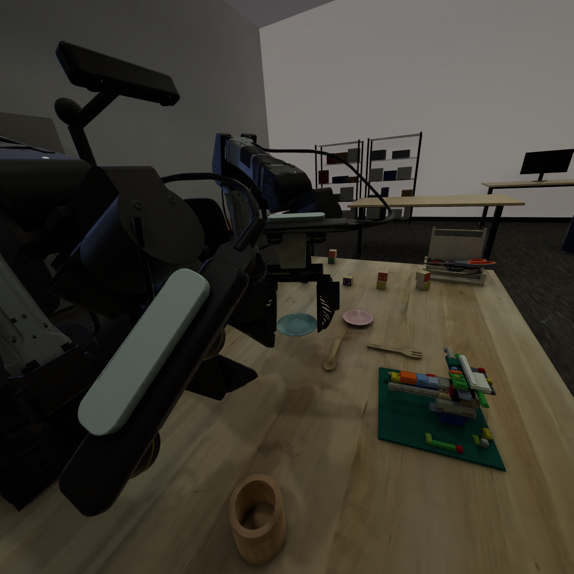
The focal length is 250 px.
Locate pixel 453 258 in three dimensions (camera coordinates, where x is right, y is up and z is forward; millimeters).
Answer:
(609, 104, 917)

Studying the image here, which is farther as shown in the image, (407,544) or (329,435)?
(329,435)

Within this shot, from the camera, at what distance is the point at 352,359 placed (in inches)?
21.55

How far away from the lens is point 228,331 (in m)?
0.68

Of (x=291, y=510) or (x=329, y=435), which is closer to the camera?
(x=291, y=510)

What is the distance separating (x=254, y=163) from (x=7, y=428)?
1929 millimetres

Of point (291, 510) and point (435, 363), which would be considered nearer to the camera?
point (291, 510)

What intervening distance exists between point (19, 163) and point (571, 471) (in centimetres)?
66.0

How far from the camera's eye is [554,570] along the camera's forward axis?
251 mm

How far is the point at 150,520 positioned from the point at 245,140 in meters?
0.67

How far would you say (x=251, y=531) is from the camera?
0.25 meters

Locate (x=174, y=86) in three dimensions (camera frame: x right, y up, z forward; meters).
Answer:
(-0.202, 0.359, 0.449)

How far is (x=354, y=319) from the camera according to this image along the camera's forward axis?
0.69 m

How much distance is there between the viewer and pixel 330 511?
0.31 m

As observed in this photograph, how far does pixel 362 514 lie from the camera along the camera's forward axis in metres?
0.30

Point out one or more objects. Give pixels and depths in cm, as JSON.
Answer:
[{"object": "brown wooden container", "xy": [268, 523], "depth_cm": 25.4}, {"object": "pink plate", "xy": [360, 318], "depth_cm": 69.1}, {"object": "white box", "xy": [445, 247], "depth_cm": 92.2}, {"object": "colourful toy brick model", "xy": [437, 421], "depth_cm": 39.9}, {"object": "orange scissors", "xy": [477, 263], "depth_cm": 83.8}, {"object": "blue plate", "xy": [298, 326], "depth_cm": 49.4}]

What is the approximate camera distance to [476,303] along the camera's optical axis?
724 millimetres

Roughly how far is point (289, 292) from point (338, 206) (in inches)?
19.83
